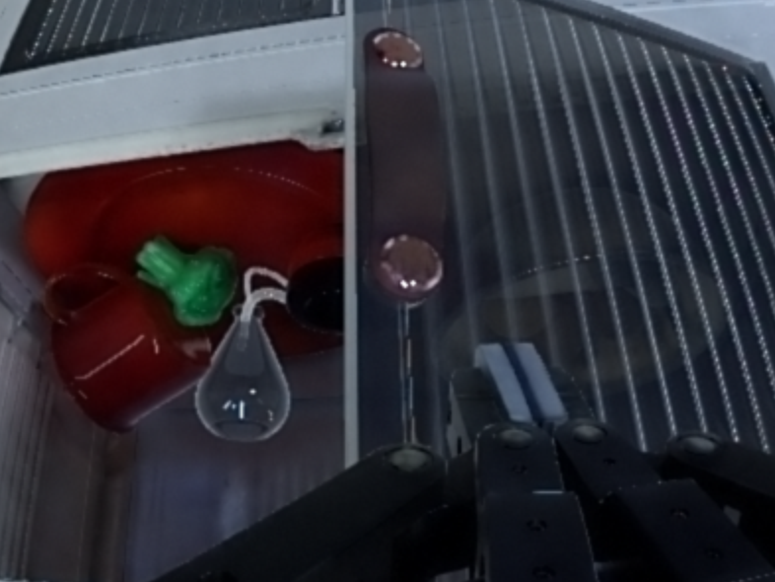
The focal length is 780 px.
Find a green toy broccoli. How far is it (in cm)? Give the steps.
Position in the image: (194, 277)
Opposite edges: (138, 272), (234, 293)
Span in pixels = sqrt((234 - 138)^2 + (293 - 272)^2) = 98 px
Physical span ≈ 6.0 cm
Distance from the camera = focal length * physical span / span in pixels = 780 * 6.0 / 98 = 47.8 cm
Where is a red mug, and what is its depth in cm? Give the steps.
Position in the image: (119, 352)
Opposite edges: (64, 266), (167, 402)
Span in pixels = sqrt((167 - 64)^2 + (402 - 266)^2) = 171 px
Physical span ≈ 10.4 cm
Distance from the camera = focal length * physical span / span in pixels = 780 * 10.4 / 171 = 47.4 cm
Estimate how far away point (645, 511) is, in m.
0.090
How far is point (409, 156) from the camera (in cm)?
19.4
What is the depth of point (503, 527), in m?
0.088
